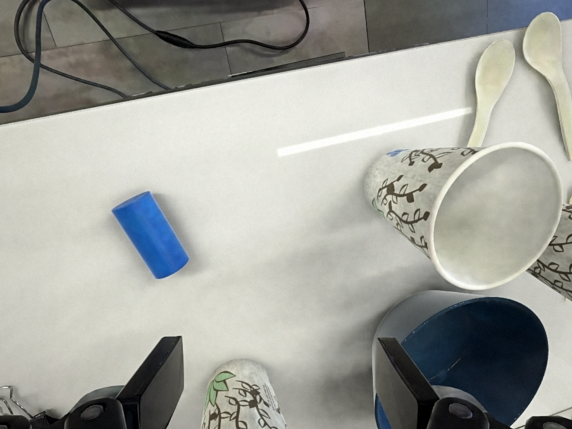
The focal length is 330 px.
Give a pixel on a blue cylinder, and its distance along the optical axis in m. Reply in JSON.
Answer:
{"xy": [152, 232], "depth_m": 0.235}

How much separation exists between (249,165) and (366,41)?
3.361ft

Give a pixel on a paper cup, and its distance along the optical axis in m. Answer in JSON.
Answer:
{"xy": [482, 239], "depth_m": 0.236}

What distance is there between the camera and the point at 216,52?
100.7cm

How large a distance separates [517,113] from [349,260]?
20.5 centimetres

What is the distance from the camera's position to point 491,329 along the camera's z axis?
0.342 meters

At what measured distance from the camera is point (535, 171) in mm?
198

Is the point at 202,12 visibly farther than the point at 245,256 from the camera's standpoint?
Yes

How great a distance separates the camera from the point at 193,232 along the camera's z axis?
271mm

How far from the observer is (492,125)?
0.302m

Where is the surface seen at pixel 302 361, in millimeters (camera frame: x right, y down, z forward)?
(17, 147, 332)

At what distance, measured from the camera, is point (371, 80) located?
0.267 metres

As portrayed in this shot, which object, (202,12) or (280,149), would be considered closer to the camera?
(280,149)

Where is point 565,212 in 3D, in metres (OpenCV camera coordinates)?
(0.225, -0.002, 0.267)

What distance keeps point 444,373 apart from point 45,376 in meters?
0.396

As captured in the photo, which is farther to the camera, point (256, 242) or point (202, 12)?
point (202, 12)

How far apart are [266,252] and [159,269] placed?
0.293ft

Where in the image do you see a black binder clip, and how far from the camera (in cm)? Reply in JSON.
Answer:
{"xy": [42, 420], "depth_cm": 27.9}

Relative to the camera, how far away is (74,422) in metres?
0.075

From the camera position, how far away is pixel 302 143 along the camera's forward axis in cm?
27.0
